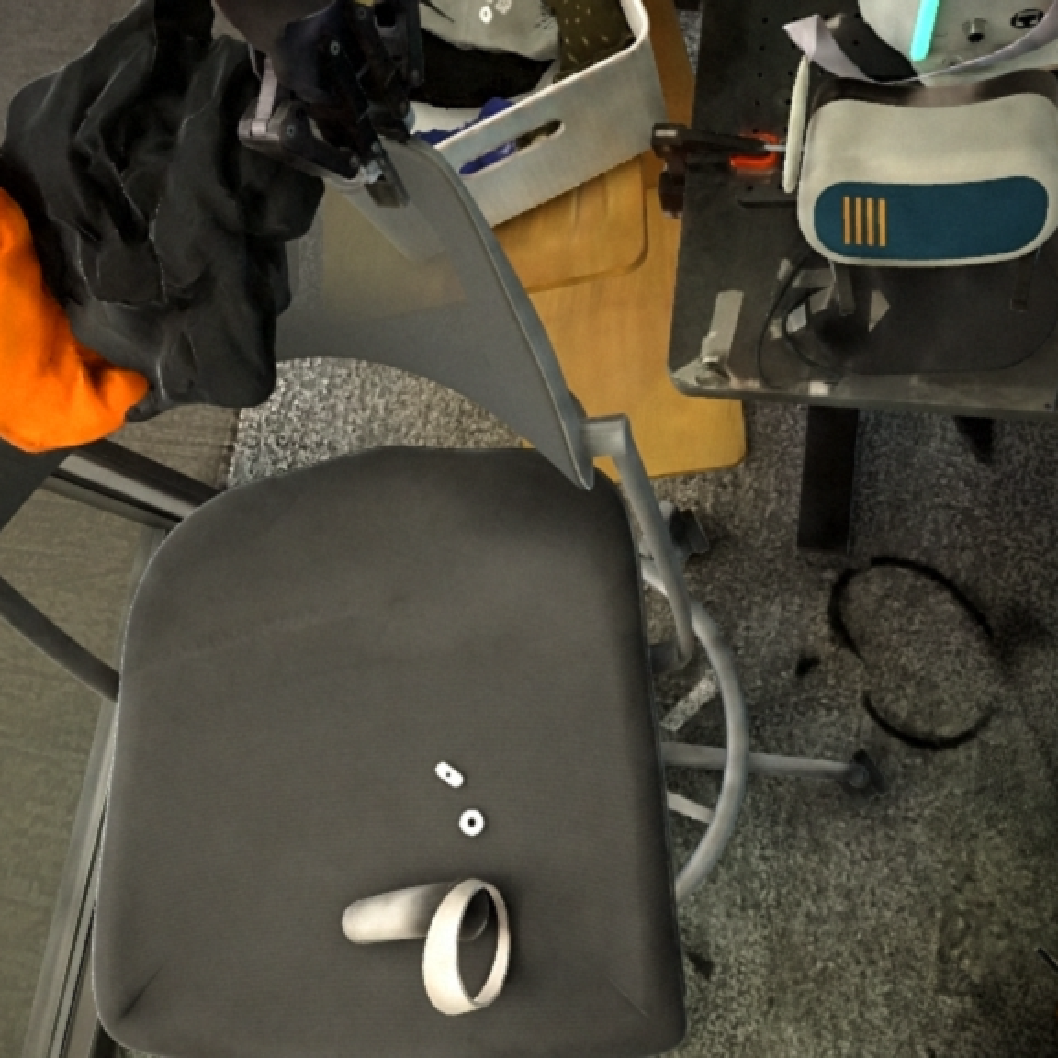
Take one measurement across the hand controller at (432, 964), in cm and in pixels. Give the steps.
True size: about 9.6 cm
Edges: (418, 886), (441, 1011)
Apparent size = sqrt((441 - 418)^2 + (1011 - 886)^2) = 127 px
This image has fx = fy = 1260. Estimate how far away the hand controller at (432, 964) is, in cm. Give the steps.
Distance from the camera = focal length * true size / apparent size = 1260 * 9.6 / 127 = 95.2 cm
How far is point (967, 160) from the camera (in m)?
0.764
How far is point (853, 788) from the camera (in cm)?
157.8
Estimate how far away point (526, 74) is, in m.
1.179
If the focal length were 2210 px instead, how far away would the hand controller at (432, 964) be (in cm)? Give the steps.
Distance from the camera = focal length * true size / apparent size = 2210 * 9.6 / 127 = 167.1 cm
